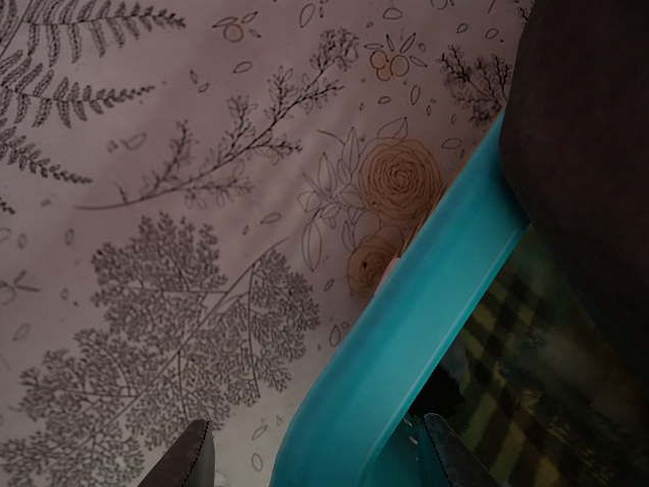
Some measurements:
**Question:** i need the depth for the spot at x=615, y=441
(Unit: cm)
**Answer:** 10.1 cm.

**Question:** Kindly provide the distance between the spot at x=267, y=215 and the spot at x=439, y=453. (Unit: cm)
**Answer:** 11.4 cm.

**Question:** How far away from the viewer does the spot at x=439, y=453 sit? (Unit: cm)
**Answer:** 8.1 cm.

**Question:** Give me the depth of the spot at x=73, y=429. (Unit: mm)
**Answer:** 155 mm.

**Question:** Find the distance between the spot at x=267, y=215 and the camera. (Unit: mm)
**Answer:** 170 mm.

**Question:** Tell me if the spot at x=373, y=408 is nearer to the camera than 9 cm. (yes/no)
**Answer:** Yes.

